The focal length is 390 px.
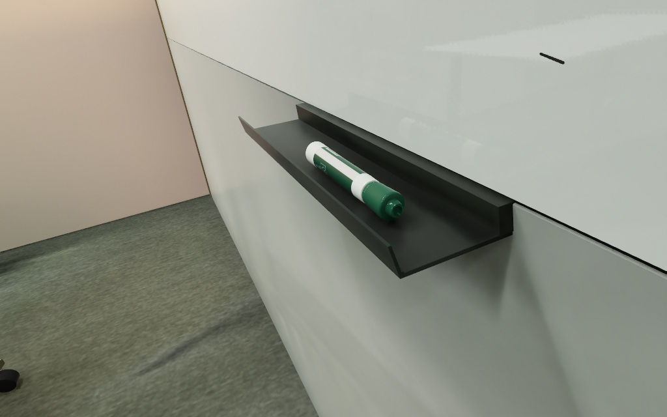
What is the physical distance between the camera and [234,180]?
121.0 cm

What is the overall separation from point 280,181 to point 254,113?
0.456 ft

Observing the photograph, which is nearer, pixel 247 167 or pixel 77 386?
pixel 247 167

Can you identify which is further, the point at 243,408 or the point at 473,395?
the point at 243,408

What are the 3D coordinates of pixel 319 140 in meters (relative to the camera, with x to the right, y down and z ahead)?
(-0.014, -0.068, 0.386)

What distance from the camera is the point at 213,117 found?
121.8 centimetres

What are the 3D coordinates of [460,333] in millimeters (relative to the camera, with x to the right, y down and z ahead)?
(98, 96, 297)

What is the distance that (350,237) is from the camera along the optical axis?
1.478 feet

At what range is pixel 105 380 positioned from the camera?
1244 mm

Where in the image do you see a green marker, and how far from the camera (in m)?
(392,207), 0.225 m

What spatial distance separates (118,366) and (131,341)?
0.108 meters

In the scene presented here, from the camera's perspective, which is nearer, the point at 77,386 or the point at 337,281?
the point at 337,281

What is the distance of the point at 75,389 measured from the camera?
122.4 cm

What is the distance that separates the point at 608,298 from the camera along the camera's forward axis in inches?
6.98

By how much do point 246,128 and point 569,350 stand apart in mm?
346

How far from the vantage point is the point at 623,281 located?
0.168 metres

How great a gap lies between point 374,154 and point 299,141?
103mm

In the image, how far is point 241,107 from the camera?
78.8cm
